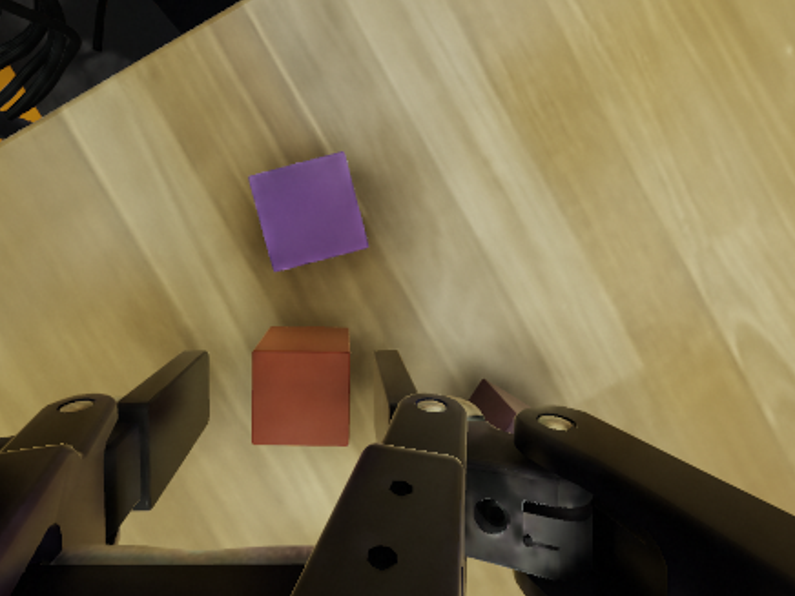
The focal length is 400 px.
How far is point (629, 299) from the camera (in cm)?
12.7
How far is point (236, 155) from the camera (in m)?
0.12
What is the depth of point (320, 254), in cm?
10.2
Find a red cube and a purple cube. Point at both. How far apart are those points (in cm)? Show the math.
Red cube: pixel (318, 398), depth ~ 10.2 cm
Purple cube: pixel (290, 206), depth ~ 10.1 cm
Difference in the image plane ~ 4.9 cm
Depth difference = 10.2 - 10.1 = 0.1 cm
Total distance = sqrt(difference in the image plane**2 + depth difference**2) = sqrt(4.9**2 + 0.1**2) = 4.9 cm
